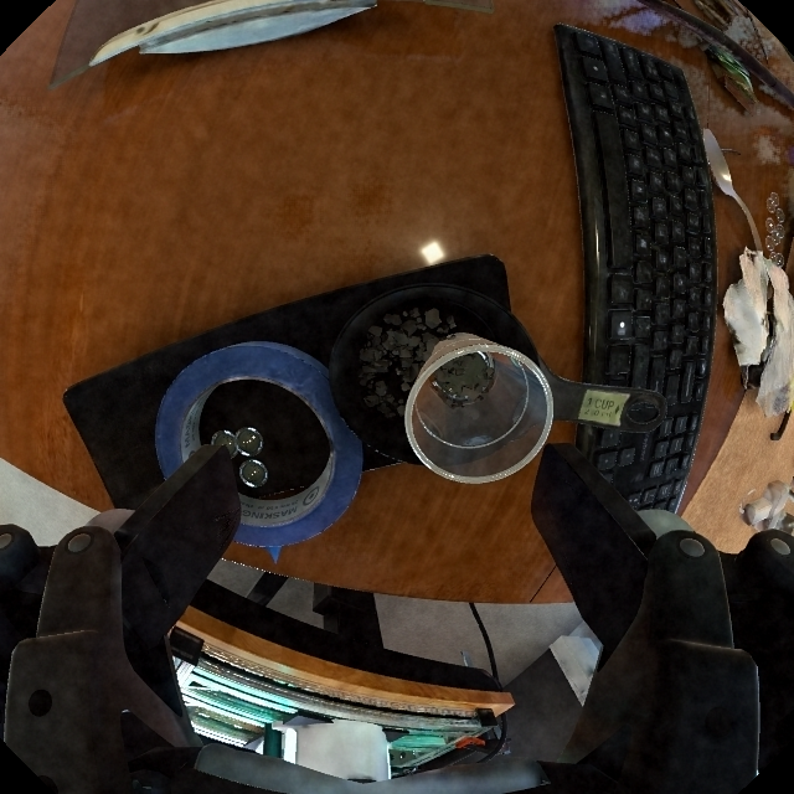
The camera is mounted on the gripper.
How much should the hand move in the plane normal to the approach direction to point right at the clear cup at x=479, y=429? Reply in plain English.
Move 0.038m right and 0.016m down.
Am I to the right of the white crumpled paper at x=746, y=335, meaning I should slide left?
No
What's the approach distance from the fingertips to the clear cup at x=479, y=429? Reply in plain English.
Estimated 0.058m.
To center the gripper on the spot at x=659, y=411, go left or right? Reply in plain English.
Right, judging by the image.
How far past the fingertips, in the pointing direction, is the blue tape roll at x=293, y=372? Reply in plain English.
0.072m along the approach axis.
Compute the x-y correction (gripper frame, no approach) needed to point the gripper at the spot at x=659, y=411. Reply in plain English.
Go 0.138m right and 0.010m down.
